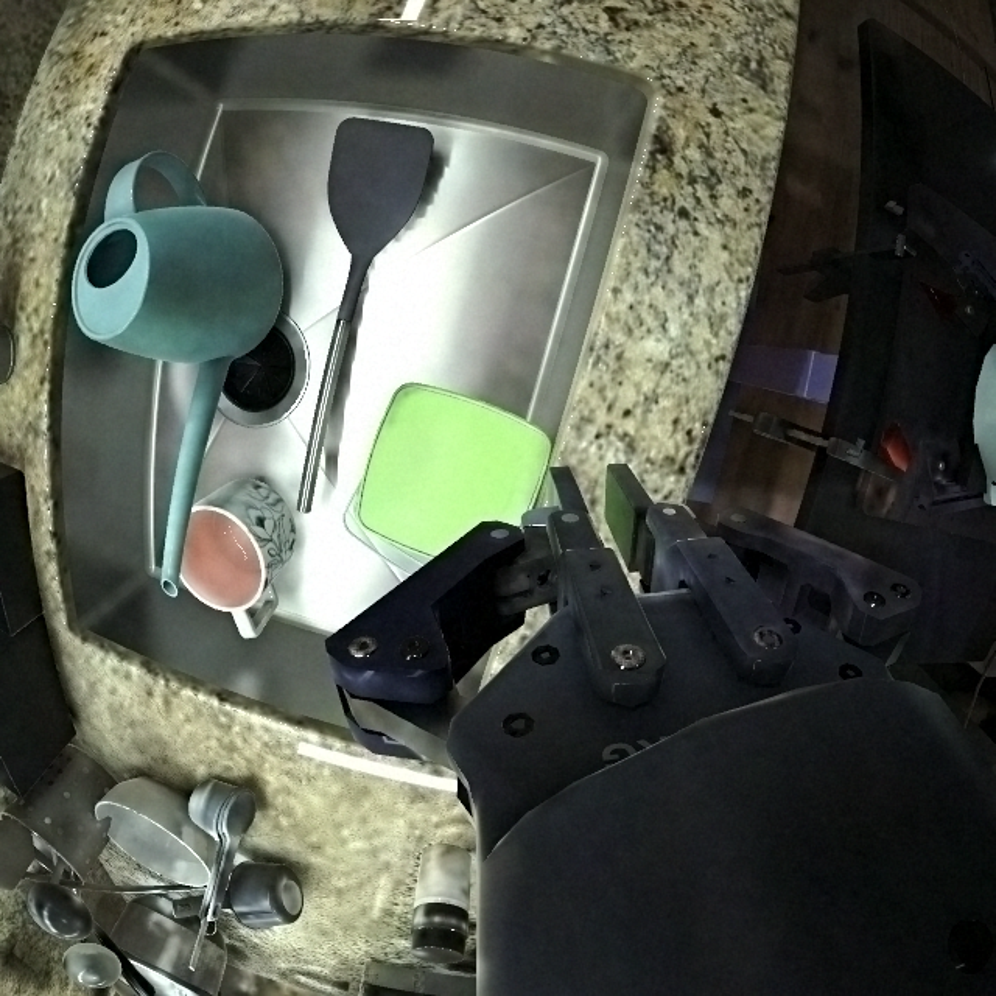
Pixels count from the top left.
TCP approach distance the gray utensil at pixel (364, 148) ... 279mm.
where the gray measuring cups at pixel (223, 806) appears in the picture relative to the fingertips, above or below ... Below.
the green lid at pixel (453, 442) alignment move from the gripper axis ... 55mm to the left; 29mm down.
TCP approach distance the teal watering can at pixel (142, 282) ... 127mm.
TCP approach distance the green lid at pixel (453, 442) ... 140mm.
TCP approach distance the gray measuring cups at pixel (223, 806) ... 43mm.
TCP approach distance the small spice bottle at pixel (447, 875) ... 35mm.
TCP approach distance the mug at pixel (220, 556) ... 238mm.
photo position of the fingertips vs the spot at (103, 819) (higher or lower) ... Higher.
